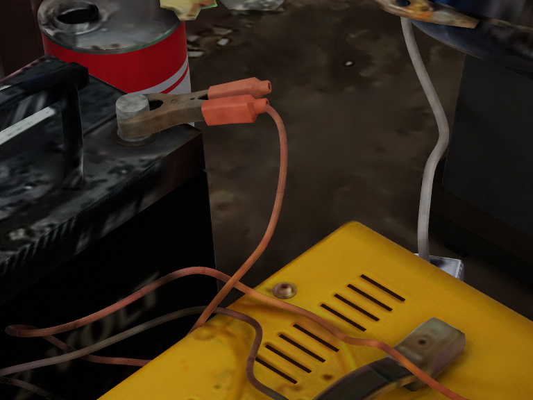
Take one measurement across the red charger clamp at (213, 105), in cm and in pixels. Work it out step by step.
True size ≈ 9.3 cm
Edge pixels: (118, 120), (266, 97)
Size in pixels = √((266 − 118)² + (120 − 97)²) = 150 px
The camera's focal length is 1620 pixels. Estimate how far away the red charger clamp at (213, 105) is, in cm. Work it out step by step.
Distance = focal length × true size / size in pixels = 1620 × 9.3 / 150 = 100.4 cm
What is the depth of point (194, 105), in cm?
96.5
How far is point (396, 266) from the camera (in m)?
0.914
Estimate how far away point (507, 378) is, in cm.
84.2
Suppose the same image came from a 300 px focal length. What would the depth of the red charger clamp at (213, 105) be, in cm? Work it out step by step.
Distance = focal length × true size / size in pixels = 300 × 9.3 / 150 = 18.6 cm
